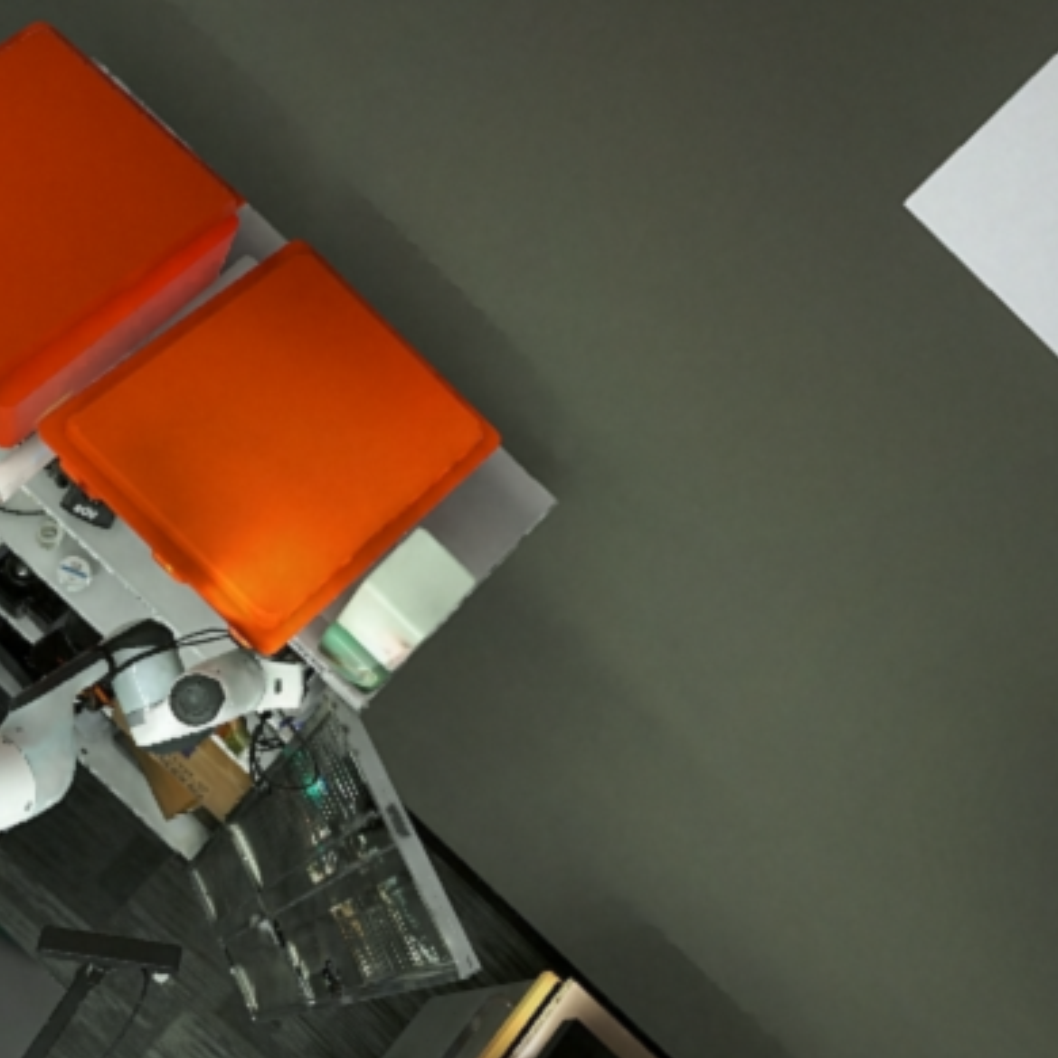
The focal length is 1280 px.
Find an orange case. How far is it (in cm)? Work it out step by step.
Location: (351, 435)
Opposite edges: (168, 329), (379, 558)
Size in pixels = √((379 - 168)² + (558 - 329)²) = 311 px
True size ≈ 38.1 cm
Distance = focal length × true size / size in pixels = 1280 × 38.1 / 311 = 156.8 cm
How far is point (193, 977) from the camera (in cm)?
316.8
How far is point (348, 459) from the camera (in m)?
1.564
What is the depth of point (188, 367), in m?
1.531
